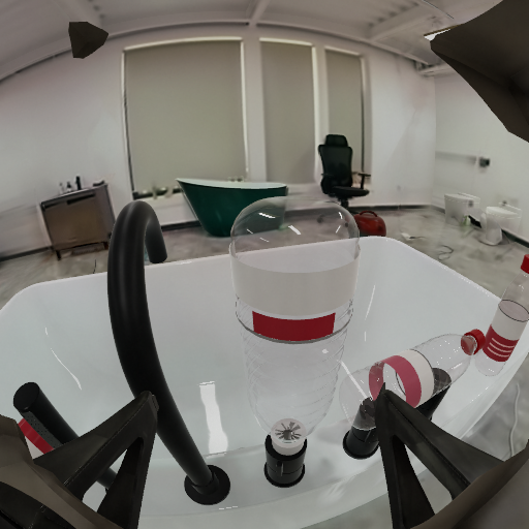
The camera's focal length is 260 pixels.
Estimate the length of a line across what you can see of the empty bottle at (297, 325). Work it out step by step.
Actual size ≈ 5.4 cm
Edge pixels: (238, 325), (348, 325)
Size in pixels = 348 − 238 = 110 px
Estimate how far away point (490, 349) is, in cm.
30.2
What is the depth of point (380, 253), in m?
0.989
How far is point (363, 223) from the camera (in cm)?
172.3
